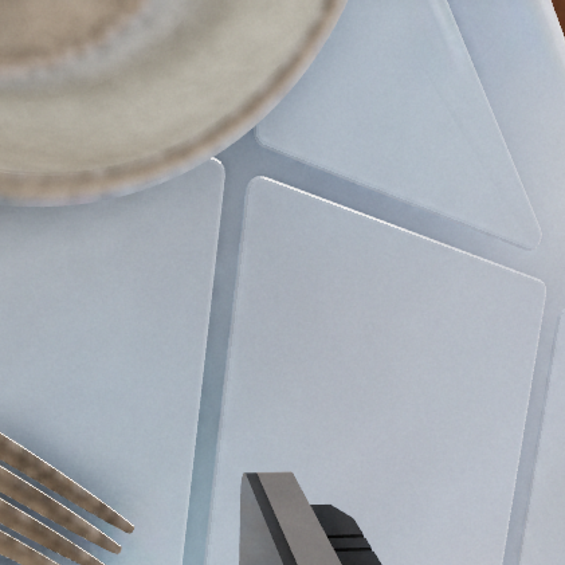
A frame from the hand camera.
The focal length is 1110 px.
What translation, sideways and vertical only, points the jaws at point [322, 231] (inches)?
right 2.1; up 1.1

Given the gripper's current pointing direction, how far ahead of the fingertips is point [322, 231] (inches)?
4.9

